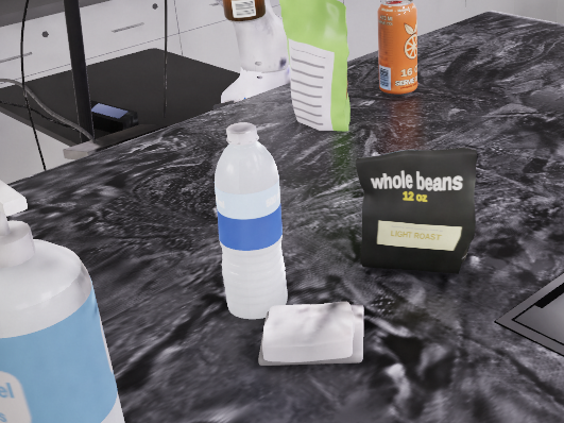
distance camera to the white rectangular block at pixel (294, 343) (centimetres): 77.7
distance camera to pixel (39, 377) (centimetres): 61.2
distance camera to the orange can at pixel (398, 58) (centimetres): 136.4
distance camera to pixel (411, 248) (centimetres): 89.9
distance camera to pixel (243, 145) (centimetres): 78.3
